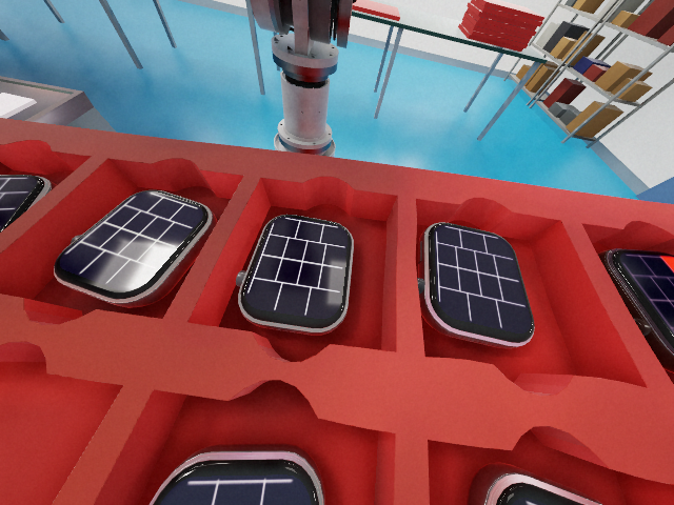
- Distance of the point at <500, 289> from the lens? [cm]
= 7.6
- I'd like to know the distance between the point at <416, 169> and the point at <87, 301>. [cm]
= 15.4
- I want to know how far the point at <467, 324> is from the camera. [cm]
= 6.9
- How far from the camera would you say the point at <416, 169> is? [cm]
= 10.0
